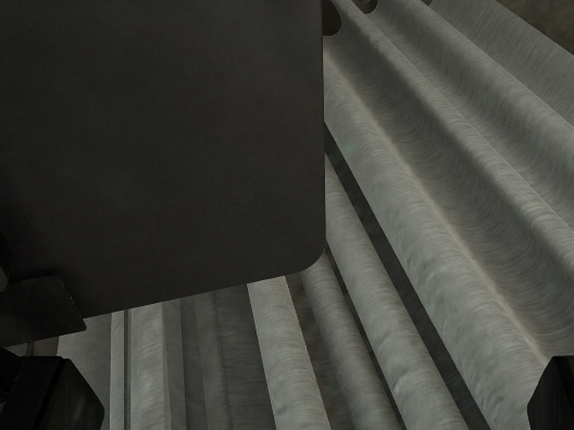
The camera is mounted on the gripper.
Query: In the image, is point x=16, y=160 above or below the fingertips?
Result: Above.
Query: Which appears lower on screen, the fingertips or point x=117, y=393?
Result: Point x=117, y=393.
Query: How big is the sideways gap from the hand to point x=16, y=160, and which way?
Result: 13.9 centimeters to the left.
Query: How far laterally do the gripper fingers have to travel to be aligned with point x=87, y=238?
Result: 12.6 centimeters to the left.
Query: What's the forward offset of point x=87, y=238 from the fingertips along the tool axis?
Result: 11.9 centimeters.
